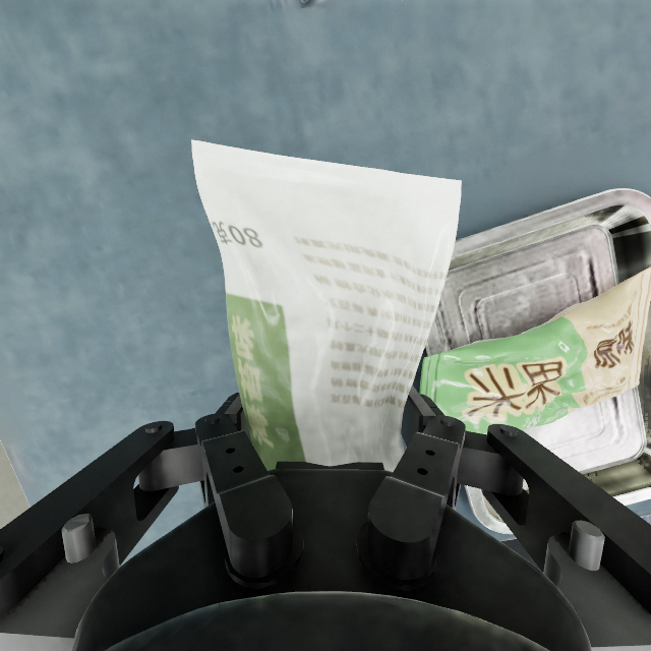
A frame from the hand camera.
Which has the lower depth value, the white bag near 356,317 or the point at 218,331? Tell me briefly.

The white bag near 356,317 is in front.

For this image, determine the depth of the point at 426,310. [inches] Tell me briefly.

It's about 4.9 inches away.

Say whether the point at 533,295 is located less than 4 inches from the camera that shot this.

No

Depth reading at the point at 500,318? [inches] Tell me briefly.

9.0 inches from the camera.

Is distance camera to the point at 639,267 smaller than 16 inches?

Yes

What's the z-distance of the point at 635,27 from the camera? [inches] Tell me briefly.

7.8 inches or so.

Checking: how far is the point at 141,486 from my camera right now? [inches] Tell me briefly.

The camera is 3.8 inches from the point at 141,486.

